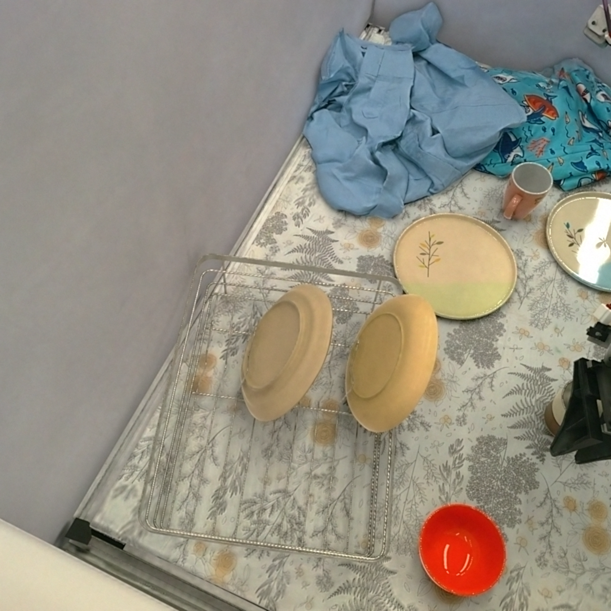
The distance between the lens and the yellow dish near x=383, y=394 is 83.9 cm.
Of the two, the light blue cloth near x=432, y=102 and the metal wire dish rack near x=294, y=266, the farther is the light blue cloth.
The pink mug near x=521, y=201 has a depth from the camera of 109.4 cm.
Pixel x=228, y=529 appears at a camera distance of 87.9 cm.
The distance from the metal wire dish rack near x=294, y=266 to the yellow dish near x=383, y=394 is 24.1 cm.
